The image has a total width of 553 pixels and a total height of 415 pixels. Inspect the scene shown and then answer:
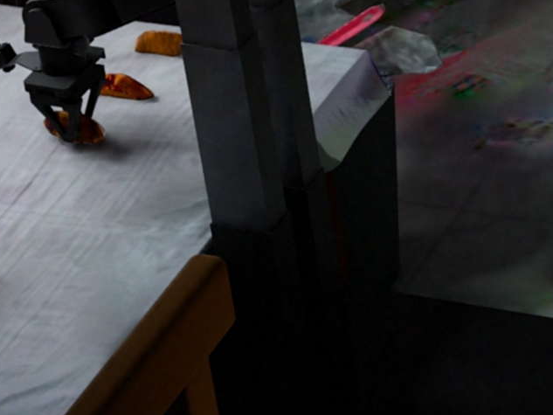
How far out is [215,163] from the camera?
3.85 metres

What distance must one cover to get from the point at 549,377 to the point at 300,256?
0.38 m

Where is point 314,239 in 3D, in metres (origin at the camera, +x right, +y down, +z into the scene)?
(0.045, 0.038, 3.976)

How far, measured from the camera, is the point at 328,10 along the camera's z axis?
4.77m

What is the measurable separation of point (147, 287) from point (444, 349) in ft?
1.56

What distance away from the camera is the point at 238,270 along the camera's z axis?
392.4 centimetres

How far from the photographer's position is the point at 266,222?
3.86 meters

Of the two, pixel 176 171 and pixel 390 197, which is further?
pixel 390 197

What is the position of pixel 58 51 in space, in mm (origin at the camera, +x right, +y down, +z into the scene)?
(-268, -193, 4128)

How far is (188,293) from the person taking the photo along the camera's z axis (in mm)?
3129

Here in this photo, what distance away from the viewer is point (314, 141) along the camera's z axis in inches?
155.36

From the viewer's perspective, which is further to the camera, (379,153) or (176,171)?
(379,153)

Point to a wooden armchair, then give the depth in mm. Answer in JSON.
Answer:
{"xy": [167, 349], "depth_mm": 3086}

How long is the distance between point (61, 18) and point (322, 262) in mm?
443

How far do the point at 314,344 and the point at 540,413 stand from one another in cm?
28.9

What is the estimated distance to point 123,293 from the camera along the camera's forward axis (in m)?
3.93

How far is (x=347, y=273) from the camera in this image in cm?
447.8
